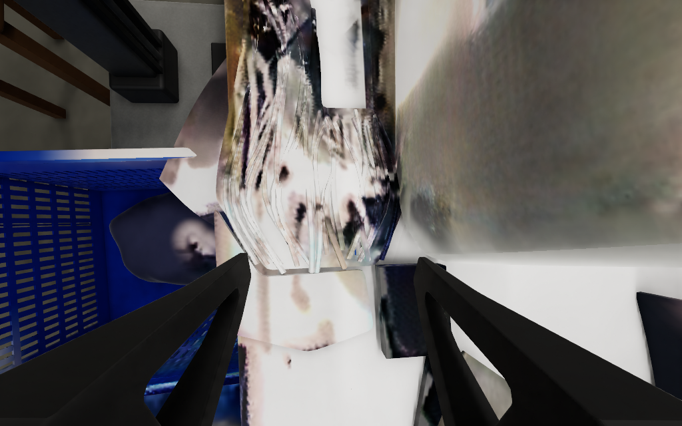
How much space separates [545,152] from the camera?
9.4cm

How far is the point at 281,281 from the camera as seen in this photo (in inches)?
8.38

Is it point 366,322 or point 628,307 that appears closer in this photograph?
point 366,322

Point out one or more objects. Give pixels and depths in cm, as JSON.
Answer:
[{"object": "blue plastic crate", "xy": [141, 253], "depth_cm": 71.2}]

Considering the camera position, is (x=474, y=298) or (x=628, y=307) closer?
(x=474, y=298)

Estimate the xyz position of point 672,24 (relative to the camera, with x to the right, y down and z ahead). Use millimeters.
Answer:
(78, -44, 62)

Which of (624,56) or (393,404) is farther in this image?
(393,404)

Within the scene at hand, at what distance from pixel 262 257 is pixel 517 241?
6.77 inches

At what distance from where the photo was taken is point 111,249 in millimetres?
871

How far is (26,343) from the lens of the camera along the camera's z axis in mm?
611

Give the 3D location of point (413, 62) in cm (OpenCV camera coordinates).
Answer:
(5.1, -10.7, 18.6)

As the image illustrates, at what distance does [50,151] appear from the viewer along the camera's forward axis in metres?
0.477

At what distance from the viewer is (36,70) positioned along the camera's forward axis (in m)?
0.866

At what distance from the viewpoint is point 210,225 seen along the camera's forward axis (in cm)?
72.8

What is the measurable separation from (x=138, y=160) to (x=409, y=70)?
21.77 inches

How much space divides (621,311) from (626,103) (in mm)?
302

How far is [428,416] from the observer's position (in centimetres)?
22.2

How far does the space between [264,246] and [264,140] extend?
3.30 inches
